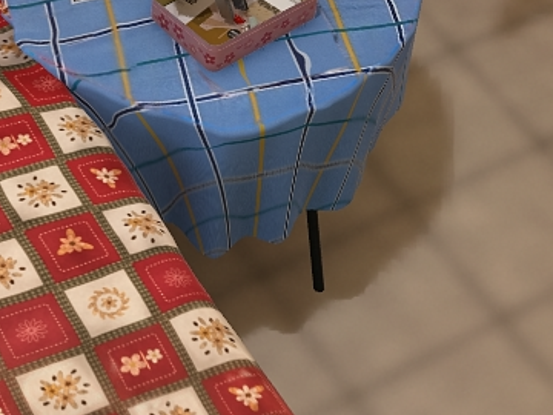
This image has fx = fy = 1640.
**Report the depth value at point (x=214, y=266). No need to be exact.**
~2.9 m

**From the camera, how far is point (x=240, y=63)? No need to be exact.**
~2.4 m

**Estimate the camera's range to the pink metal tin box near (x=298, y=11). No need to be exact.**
~2.4 m

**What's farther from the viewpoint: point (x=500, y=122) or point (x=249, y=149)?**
Point (x=500, y=122)

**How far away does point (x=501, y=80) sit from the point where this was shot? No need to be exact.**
~3.2 m

